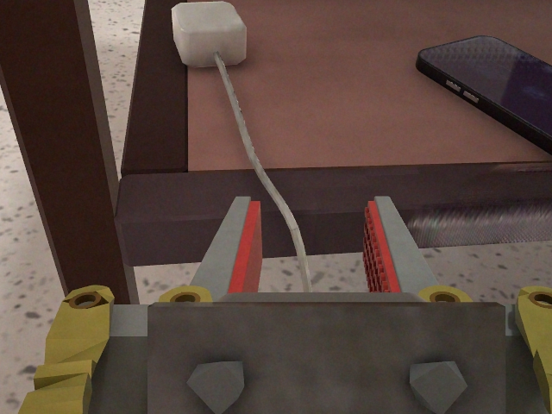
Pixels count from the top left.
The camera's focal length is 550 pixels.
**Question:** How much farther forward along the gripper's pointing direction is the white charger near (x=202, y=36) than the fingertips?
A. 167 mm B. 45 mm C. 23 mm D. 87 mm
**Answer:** A.

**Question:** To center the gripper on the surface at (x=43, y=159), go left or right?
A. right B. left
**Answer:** B.

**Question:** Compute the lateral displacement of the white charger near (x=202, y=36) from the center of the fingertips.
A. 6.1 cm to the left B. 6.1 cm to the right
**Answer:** A.

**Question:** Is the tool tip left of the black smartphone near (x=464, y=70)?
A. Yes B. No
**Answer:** A.

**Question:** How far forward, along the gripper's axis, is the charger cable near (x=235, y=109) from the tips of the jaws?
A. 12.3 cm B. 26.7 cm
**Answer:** A.

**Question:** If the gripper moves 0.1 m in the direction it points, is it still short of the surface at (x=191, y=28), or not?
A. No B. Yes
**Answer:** B.

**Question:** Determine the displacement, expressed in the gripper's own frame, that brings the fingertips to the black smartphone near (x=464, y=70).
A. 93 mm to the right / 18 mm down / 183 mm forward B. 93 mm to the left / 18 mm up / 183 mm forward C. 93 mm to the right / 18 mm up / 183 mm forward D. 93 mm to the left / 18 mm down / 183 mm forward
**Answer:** C.

